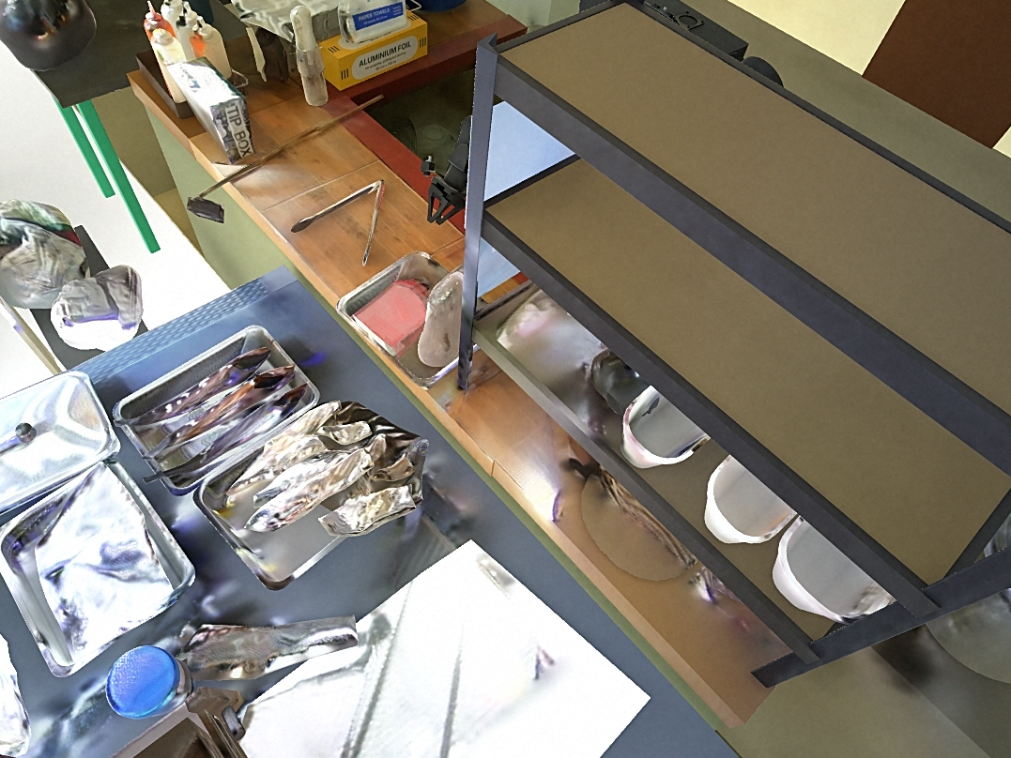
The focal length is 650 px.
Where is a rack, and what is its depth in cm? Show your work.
Location: (794, 332)
Endpoints: (651, 513), (879, 144)
Span in the image = sqrt((879 - 651)**2 + (513 - 144)**2) = 434 px
Physical span ~ 65.5 cm
Depth = focal length * physical span / span in the image = 650 * 65.5 / 434 = 98.1 cm
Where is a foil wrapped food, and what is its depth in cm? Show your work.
Location: (393, 506)
Endpoints: (327, 532), (412, 492)
Span in the image = sqrt((412 - 327)**2 + (532 - 492)**2) = 94 px
Physical span ~ 18.5 cm
Depth = focal length * physical span / span in the image = 650 * 18.5 / 94 = 127.9 cm
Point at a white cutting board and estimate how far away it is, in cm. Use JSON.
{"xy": [491, 731], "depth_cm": 122.7}
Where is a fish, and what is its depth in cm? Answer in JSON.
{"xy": [225, 412], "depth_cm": 152.5}
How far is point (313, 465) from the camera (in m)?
1.409
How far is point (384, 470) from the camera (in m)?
1.409
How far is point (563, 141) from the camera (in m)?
0.859
